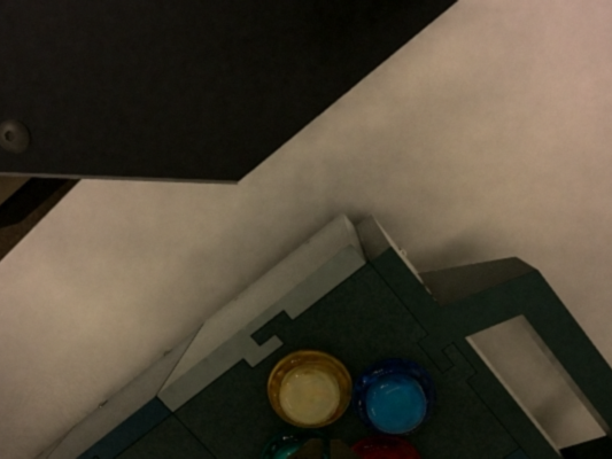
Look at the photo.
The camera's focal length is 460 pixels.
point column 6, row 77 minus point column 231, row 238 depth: -13 centimetres
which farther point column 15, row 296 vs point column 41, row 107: point column 15, row 296
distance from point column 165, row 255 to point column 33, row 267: 7 centimetres
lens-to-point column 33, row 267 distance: 26 centimetres
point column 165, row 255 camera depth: 26 centimetres
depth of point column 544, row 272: 25 centimetres
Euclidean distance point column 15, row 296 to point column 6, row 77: 19 centimetres
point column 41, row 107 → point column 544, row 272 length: 25 centimetres
